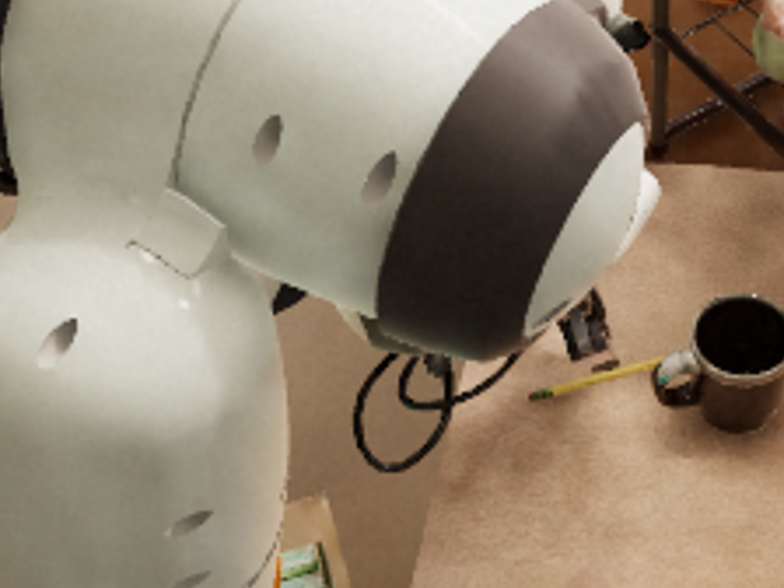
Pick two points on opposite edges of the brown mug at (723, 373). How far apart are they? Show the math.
Actual span ~ 10.1 cm
Edges: (702, 416), (762, 296)
Span in pixels = sqrt((762 - 702)**2 + (416 - 296)**2) = 134 px
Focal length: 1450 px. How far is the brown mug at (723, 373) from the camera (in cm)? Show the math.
Depth = focal length * actual span / span in pixels = 1450 * 10.1 / 134 = 109.3 cm
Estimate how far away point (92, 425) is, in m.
0.375
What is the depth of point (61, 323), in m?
0.380
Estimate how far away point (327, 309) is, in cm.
215.4
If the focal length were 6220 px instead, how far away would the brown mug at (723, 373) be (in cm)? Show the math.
Depth = focal length * actual span / span in pixels = 6220 * 10.1 / 134 = 468.8 cm
